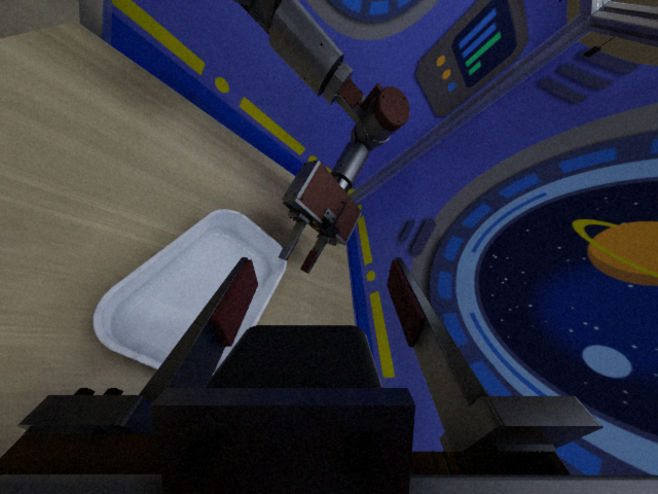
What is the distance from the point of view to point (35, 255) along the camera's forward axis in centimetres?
21.9

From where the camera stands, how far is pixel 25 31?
937mm

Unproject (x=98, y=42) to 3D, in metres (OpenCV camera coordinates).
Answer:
(-0.456, -0.404, 0.381)

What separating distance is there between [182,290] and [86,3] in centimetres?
58.8

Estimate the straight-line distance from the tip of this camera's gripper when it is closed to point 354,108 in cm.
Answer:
35.6

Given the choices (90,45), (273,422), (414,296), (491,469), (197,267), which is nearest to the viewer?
(273,422)

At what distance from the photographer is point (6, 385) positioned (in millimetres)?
177

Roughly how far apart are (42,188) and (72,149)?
0.258ft

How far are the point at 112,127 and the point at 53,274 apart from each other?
26.9 centimetres

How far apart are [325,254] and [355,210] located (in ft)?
0.742

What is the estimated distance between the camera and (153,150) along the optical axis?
0.365 metres

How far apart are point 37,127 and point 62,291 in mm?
243

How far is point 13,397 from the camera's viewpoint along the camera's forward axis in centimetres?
17.7

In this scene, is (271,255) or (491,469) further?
(271,255)

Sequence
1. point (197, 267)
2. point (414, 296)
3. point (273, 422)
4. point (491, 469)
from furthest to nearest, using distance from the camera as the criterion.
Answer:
point (197, 267) → point (414, 296) → point (491, 469) → point (273, 422)

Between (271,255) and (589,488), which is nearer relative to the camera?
(589,488)

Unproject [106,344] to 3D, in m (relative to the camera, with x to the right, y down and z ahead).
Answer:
(-0.214, 0.093, 0.185)

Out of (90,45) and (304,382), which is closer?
(304,382)

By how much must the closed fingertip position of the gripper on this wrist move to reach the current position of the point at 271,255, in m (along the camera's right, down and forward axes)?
(-0.115, 0.002, 0.281)

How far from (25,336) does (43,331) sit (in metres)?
0.010

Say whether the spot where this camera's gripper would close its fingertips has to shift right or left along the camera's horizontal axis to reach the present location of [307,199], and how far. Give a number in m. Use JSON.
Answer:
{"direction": "left", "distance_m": 0.030}

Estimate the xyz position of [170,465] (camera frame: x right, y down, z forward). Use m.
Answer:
(-0.017, 0.023, 0.021)

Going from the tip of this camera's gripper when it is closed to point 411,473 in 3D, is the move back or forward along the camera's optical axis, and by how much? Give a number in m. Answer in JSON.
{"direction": "back", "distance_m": 0.073}

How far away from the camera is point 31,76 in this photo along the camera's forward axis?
0.939ft

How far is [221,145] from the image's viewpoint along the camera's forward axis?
0.490 metres

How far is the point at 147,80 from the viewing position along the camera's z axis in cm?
42.2

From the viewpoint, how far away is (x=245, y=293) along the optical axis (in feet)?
0.352
